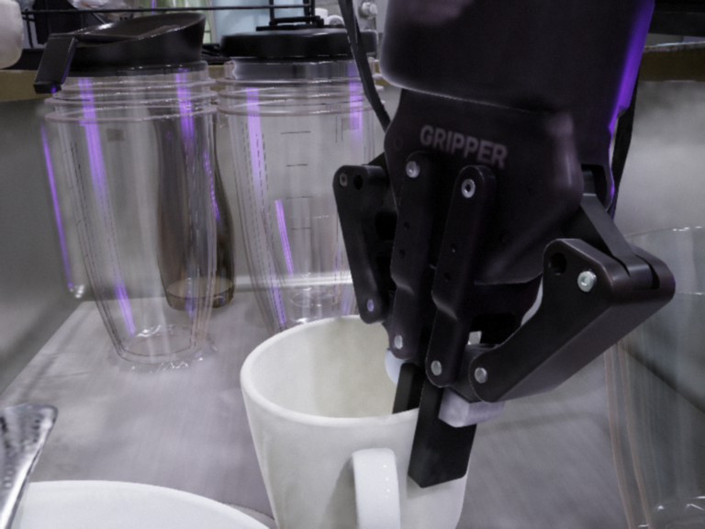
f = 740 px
**Question:** Which is closer to the camera if you compare the clear blender jar seen at column 136, row 116 and pixel column 473, row 51? Tell me briefly.
**Answer:** That would be pixel column 473, row 51.

**Question:** Is pixel column 44, row 162 nearer to the point the photo was taken from than pixel column 1, row 509? Reply YES or NO.
**Answer:** NO

**Question:** What's the distance between pixel column 1, row 509 and the clear blender jar seen at column 136, row 116? Tell me briefly.
**Answer:** I get 25.6 centimetres.

